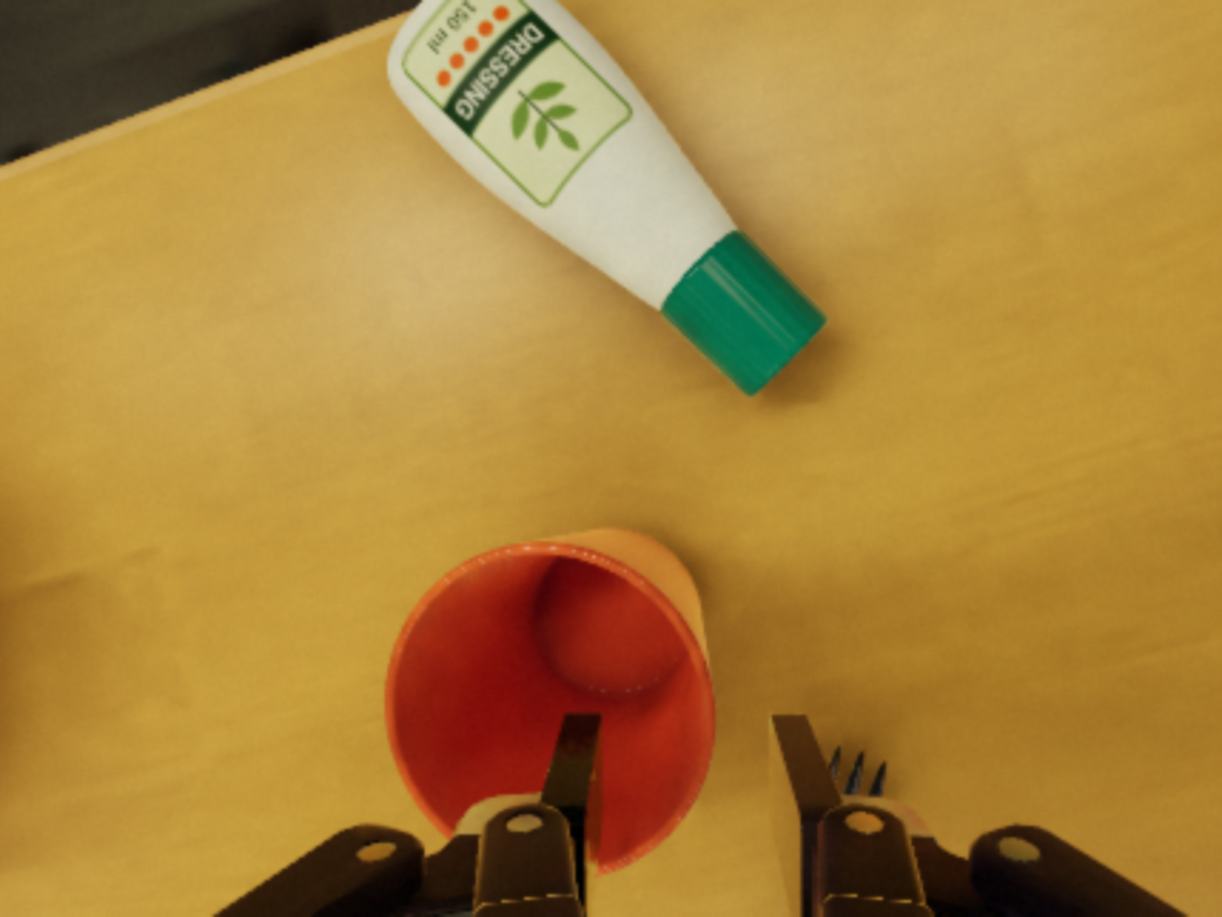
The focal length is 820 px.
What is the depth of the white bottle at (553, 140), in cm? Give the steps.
Real size ≈ 5.1 cm
Endpoints: (498, 196), (623, 71)
Size in the image = √((623 - 498)² + (196 - 71)²) = 177 px
Distance from the camera = focal length · real size / size in the image = 820 · 5.1 / 177 = 23.6 cm
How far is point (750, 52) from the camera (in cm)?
26.0
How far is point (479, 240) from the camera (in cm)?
27.3
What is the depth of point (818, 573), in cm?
26.1
